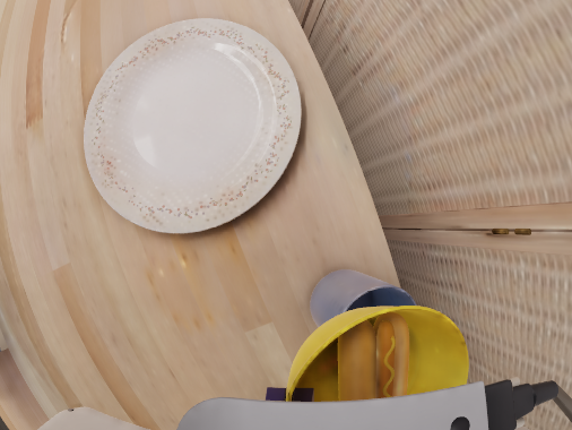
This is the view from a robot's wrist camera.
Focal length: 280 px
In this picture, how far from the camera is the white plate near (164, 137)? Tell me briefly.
Approximately 11 inches.
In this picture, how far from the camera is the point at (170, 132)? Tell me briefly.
Approximately 11 inches.
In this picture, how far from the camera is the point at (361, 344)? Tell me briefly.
Approximately 5 inches.
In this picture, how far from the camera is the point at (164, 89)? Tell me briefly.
Approximately 11 inches.
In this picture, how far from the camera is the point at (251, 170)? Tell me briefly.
Approximately 11 inches.
